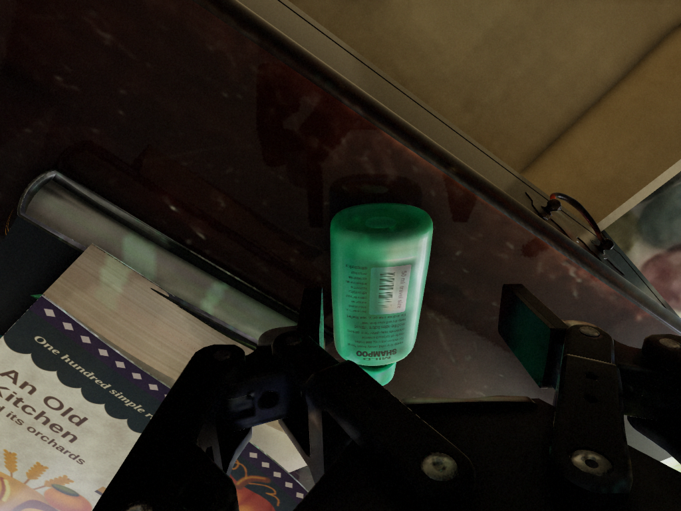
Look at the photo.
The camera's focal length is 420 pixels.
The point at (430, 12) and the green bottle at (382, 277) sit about 32 centimeters from each other.
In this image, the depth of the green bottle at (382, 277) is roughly 16 centimeters.
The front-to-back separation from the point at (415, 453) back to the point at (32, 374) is 7 centimeters.
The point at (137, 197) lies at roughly 17 centimeters from the camera.
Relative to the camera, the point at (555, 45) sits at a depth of 40 centimeters.
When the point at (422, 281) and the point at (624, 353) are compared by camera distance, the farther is the point at (422, 281).
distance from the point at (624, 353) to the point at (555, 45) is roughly 39 centimeters
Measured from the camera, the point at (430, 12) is 38 centimeters away.
